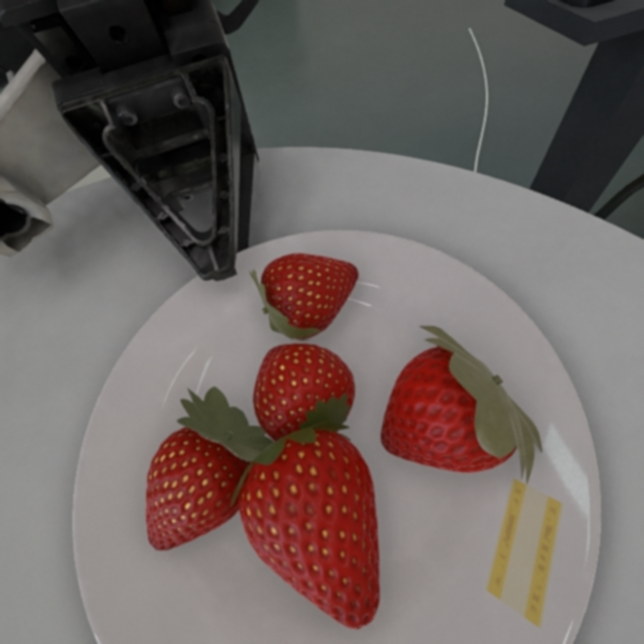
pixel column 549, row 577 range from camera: 0.073 m
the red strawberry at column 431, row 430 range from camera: 0.076 m
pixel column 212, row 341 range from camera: 0.127 m
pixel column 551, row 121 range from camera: 1.287 m
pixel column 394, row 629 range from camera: 0.074 m
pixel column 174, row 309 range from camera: 0.131 m
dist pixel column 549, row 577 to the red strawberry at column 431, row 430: 0.042 m
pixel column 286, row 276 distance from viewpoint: 0.104 m
